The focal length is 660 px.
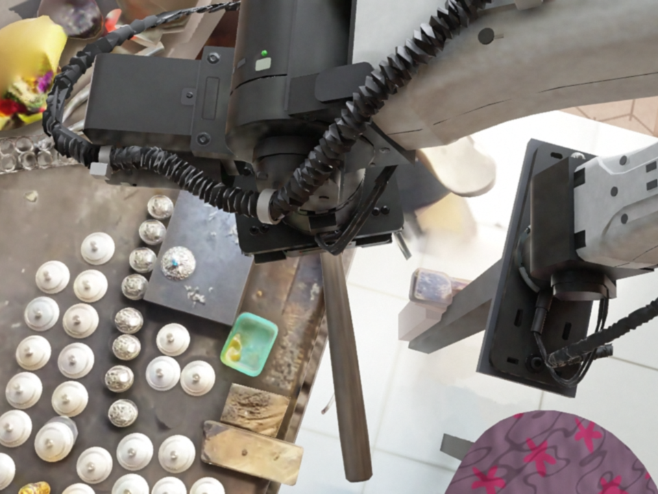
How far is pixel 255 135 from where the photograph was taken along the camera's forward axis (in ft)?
0.783

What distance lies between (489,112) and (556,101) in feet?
0.072

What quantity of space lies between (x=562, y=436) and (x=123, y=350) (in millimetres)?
607

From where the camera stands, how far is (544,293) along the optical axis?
0.521m

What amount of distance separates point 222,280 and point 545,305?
261 millimetres

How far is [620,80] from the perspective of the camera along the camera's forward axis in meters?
0.199

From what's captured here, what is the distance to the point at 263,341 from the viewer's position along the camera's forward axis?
1.803 ft

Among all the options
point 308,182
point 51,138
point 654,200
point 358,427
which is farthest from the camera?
point 51,138

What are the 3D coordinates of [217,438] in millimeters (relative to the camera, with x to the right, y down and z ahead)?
(-86, 148, 518)

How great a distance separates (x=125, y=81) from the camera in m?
0.291

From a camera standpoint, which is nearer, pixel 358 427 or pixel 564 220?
pixel 564 220

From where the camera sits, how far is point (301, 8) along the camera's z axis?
23.2 cm

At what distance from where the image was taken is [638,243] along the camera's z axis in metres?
0.364

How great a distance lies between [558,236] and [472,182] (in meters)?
0.755

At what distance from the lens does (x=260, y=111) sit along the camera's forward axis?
227 mm

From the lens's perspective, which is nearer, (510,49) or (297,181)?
(510,49)

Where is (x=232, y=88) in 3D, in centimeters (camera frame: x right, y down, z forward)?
(-3.5, -5.8, 24.4)
